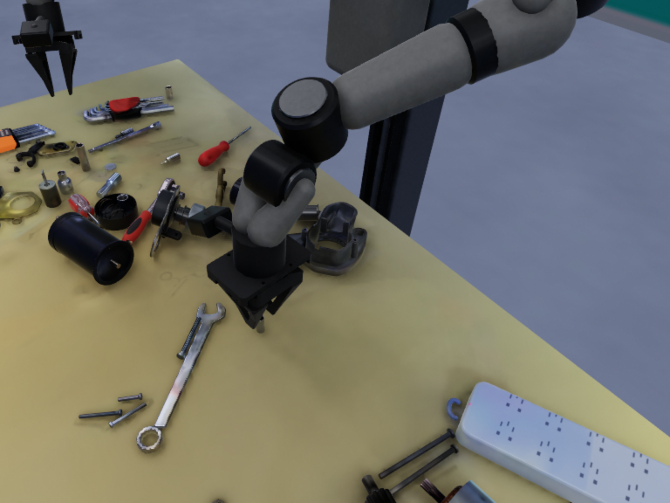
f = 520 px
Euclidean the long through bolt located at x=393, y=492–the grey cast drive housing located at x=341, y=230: 37.6 centimeters
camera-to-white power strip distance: 50.2 centimeters
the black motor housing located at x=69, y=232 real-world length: 12.4 centimeters
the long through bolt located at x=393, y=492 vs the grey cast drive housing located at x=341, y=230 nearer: the long through bolt
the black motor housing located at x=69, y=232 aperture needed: 6.0 centimeters
